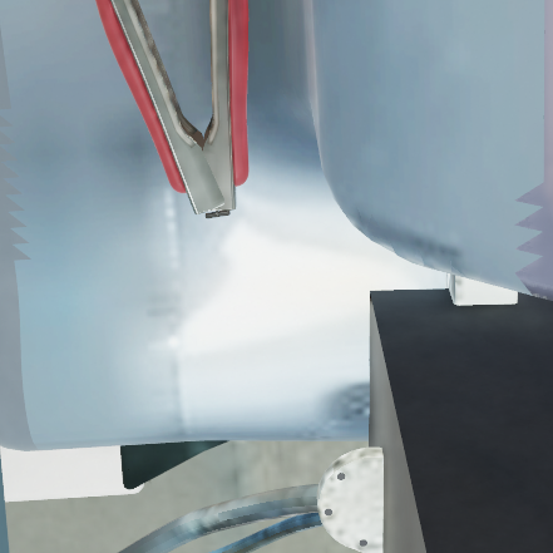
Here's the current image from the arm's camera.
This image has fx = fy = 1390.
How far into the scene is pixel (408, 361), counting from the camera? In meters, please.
0.563 meters

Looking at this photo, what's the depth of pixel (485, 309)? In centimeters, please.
60.6 centimeters

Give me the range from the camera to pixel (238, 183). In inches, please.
22.9 inches

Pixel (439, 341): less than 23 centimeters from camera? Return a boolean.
false

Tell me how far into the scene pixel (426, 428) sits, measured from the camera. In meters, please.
0.515 meters

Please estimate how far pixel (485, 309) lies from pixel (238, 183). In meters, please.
0.121 meters

